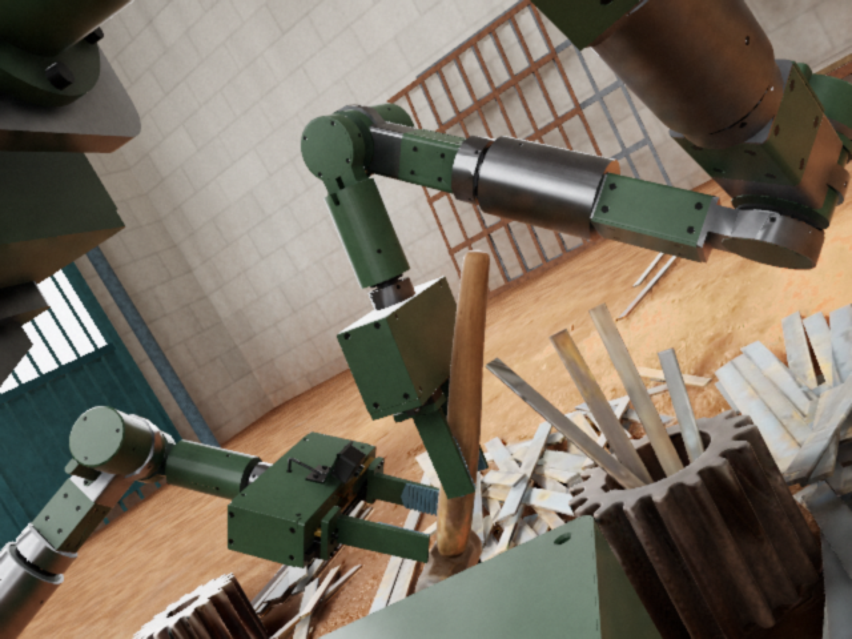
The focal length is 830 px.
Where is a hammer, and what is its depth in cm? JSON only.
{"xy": [473, 372], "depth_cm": 65.2}
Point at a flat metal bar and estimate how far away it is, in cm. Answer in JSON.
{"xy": [567, 344], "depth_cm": 88.6}
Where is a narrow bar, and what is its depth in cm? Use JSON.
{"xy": [658, 429], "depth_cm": 86.2}
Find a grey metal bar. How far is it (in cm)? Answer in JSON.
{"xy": [674, 388], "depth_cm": 84.2}
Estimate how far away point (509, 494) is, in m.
1.298
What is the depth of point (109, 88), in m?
0.402
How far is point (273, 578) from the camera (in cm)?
166.2
